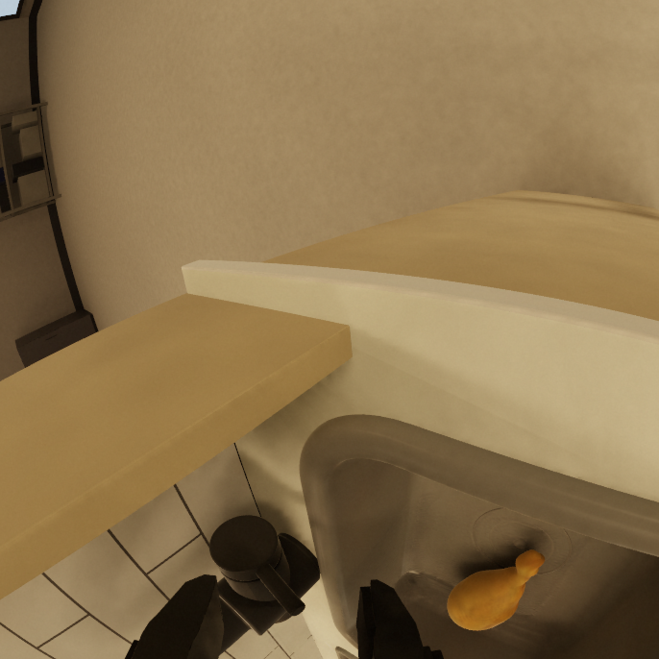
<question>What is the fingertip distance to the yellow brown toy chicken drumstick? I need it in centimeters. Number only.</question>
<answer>12.5</answer>
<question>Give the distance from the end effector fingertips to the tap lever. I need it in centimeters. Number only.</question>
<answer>3.8</answer>
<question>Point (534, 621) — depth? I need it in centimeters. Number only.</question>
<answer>16.9</answer>
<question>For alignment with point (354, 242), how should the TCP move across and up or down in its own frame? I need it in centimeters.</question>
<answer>right by 3.0 / up by 14.3</answer>
